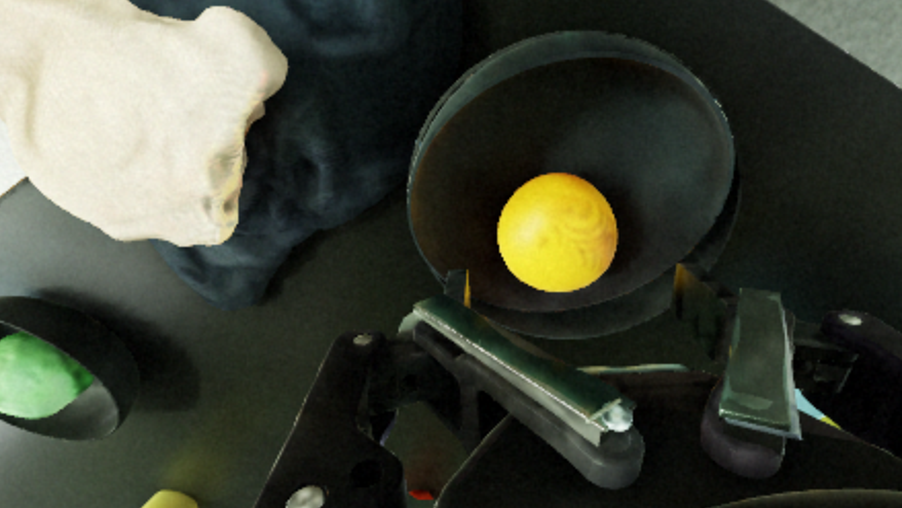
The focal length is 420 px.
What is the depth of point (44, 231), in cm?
33.4
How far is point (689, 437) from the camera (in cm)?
7.9
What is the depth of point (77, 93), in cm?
17.4
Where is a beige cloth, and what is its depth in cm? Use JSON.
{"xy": [124, 144], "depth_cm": 17.8}
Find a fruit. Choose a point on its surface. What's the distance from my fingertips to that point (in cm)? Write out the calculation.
Where the fingertips would meet: at (568, 276), depth ≈ 17.1 cm
Fruit: at (576, 223), depth ≈ 21.3 cm
Forward = object depth - fingertip depth = 21.3 - 17.1 = 4.2 cm
Right of the fingertips ≈ 1.2 cm
Down from the fingertips ≈ -2.8 cm
Straight-line distance = √(forward² + right² + down²) = √(4.2² + 1.2² + (-2.8)²) = 5.2 cm
